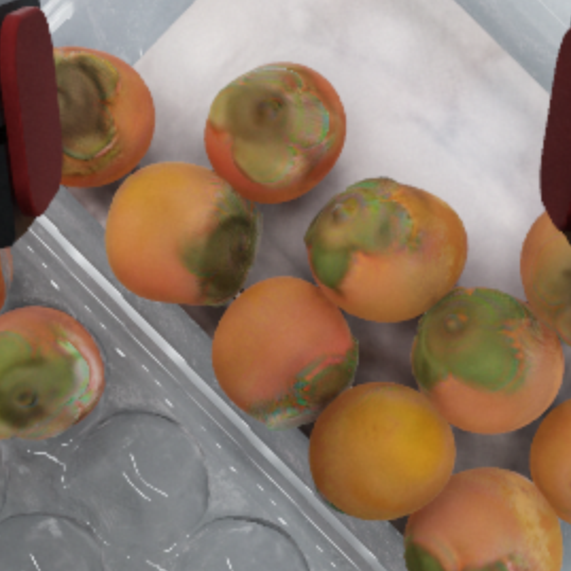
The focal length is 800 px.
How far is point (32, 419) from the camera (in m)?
0.223
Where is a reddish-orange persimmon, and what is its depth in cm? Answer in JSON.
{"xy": [266, 147], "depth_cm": 21.2}
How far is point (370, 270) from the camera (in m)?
0.211
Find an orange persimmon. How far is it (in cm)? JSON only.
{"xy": [493, 366], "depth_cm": 20.5}
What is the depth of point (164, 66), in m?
0.256
